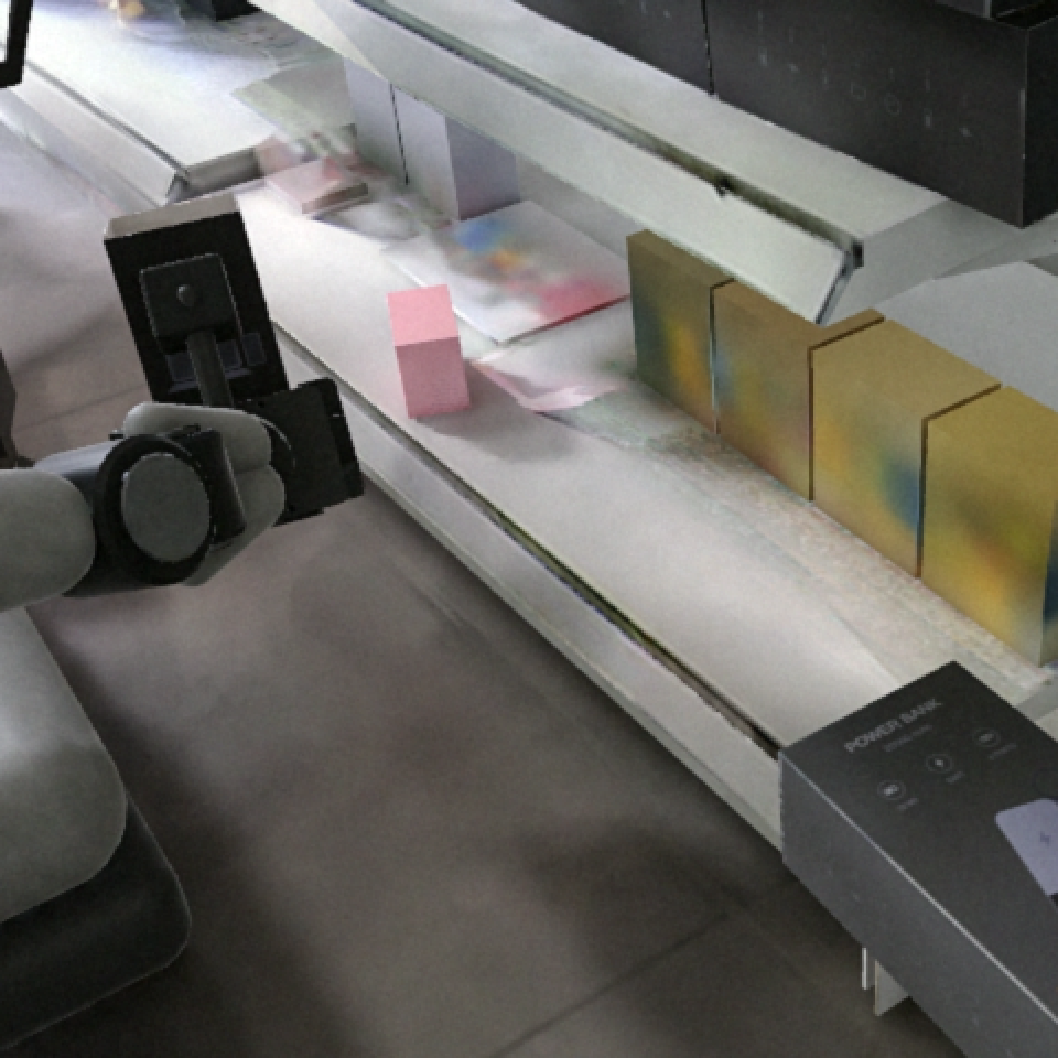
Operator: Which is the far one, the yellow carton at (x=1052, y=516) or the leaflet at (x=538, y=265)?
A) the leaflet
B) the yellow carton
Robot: A)
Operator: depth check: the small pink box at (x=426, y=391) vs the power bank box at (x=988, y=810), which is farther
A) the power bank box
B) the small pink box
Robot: B)
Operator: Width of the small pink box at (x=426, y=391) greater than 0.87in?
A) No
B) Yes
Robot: B)
